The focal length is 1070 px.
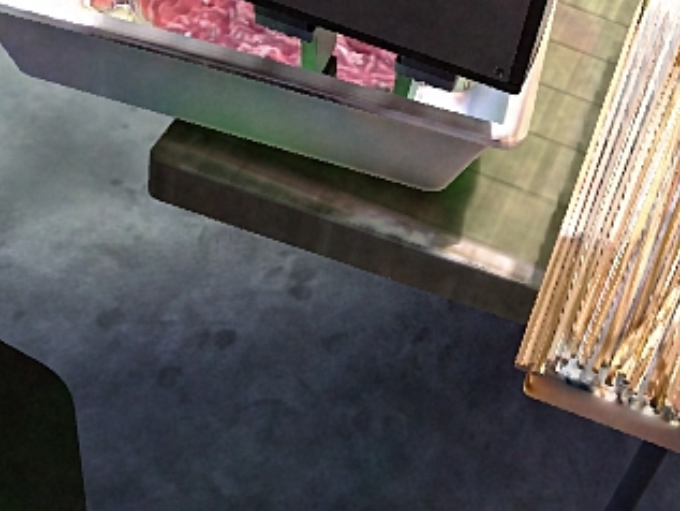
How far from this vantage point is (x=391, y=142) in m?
0.478

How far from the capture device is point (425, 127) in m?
0.444

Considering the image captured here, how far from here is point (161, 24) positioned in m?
0.547

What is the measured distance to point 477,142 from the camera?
442 mm

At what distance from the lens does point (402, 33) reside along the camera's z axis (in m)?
0.410

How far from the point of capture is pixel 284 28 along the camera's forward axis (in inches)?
17.32

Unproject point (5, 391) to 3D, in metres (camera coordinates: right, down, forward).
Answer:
(-0.257, 0.103, 0.904)

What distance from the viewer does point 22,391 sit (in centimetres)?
90.6

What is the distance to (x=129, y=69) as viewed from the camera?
0.491 m

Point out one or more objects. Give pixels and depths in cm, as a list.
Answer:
- white plastic tray [48, 35]: 48.7 cm
